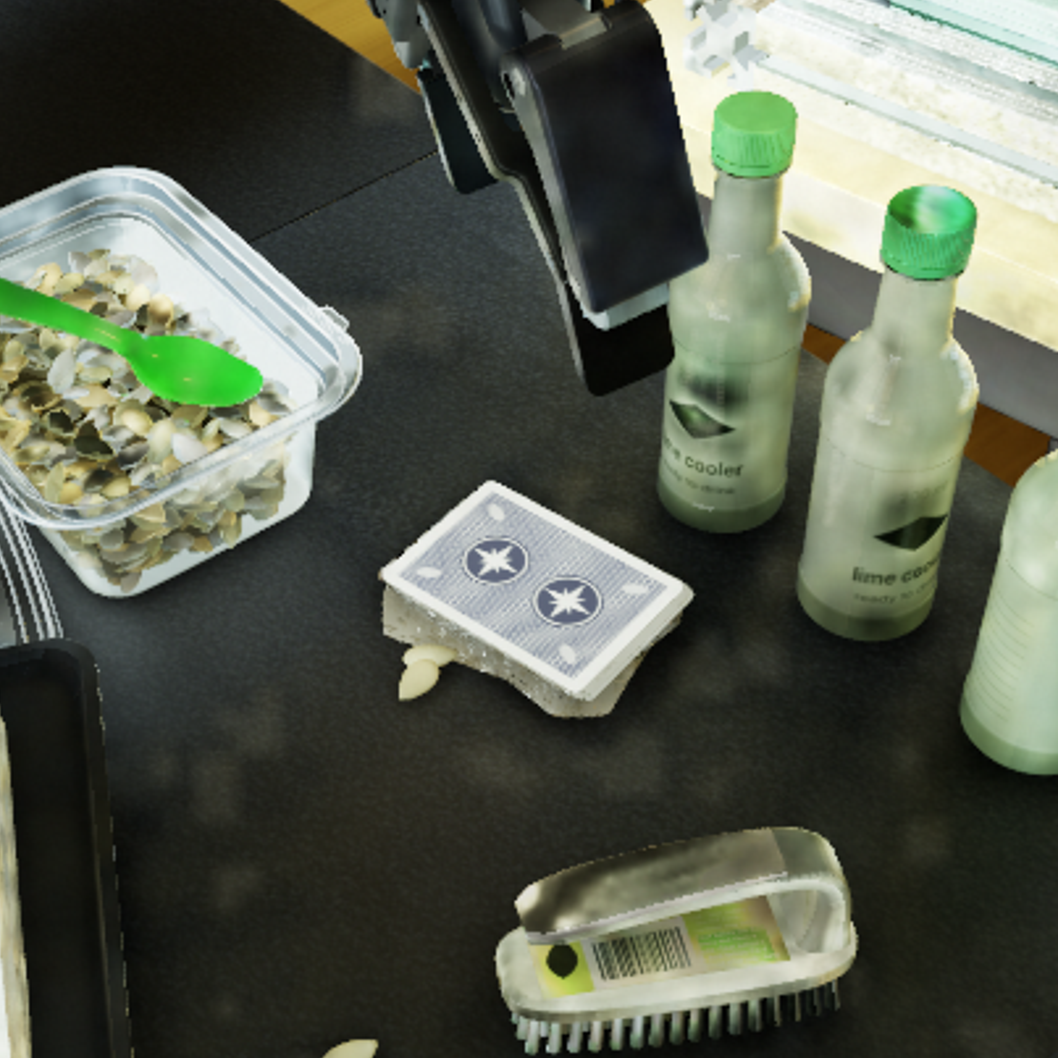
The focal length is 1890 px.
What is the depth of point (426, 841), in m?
0.611
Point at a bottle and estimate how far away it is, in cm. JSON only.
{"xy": [746, 434], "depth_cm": 65.9}
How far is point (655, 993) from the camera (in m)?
0.534
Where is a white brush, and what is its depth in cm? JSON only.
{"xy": [754, 888], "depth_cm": 51.6}
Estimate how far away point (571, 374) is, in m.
0.764
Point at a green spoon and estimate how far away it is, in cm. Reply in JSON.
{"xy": [200, 368], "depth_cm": 70.5}
